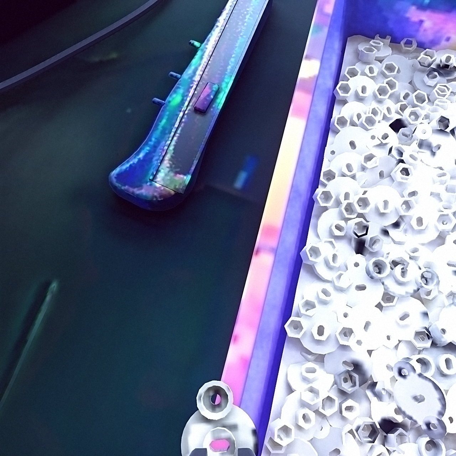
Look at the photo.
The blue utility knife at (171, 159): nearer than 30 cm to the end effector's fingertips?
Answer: Yep
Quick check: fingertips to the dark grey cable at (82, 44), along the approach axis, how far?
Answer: 17.2 cm
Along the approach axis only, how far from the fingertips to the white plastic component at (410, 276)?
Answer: 8.5 cm
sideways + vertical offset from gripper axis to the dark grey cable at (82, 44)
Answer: 7.7 cm left and 11.1 cm up
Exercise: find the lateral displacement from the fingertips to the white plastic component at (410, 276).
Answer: 7.6 cm right
